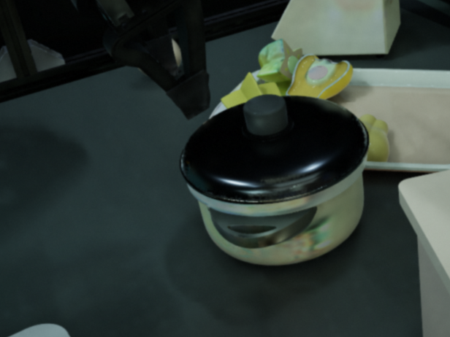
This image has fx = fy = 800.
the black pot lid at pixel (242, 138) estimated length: 11.6 cm.
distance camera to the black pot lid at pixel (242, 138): 49.3 cm.
